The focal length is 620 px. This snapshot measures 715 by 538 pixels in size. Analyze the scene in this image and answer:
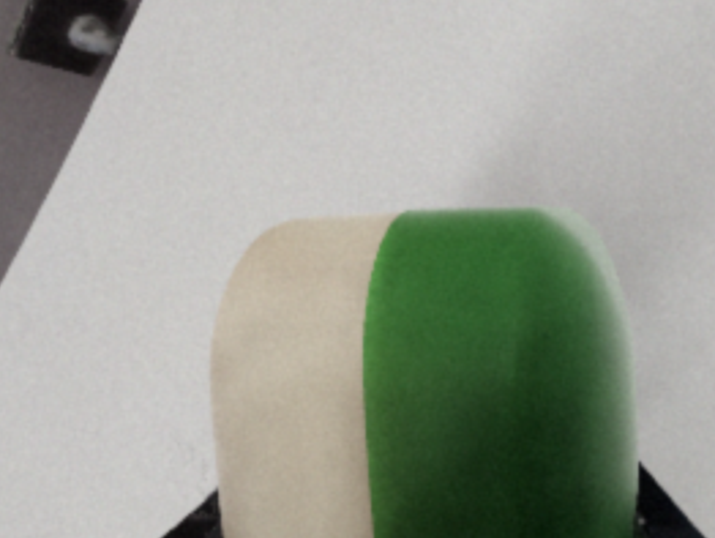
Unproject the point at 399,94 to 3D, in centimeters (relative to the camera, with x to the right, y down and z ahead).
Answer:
(1.5, -5.4, 19.9)

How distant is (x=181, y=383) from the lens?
0.244m

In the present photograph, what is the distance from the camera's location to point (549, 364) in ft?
0.209

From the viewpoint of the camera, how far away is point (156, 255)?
0.796ft

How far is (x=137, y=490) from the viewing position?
258mm

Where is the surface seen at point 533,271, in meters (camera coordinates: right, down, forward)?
(0.020, 0.000, 0.066)

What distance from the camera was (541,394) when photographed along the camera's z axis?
0.207 feet

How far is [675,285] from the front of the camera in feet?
0.550

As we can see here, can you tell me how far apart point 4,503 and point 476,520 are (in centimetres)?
28.2

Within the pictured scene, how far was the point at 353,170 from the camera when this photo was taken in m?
0.208

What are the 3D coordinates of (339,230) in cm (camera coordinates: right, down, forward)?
(-0.1, -0.5, 8.1)

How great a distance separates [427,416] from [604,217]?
5.17 inches

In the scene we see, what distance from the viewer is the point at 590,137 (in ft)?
0.574

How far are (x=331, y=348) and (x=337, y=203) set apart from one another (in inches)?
5.64

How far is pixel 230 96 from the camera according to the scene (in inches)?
8.81

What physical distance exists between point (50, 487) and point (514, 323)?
268 millimetres

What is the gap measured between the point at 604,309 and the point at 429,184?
0.127 meters

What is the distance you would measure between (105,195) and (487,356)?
214mm
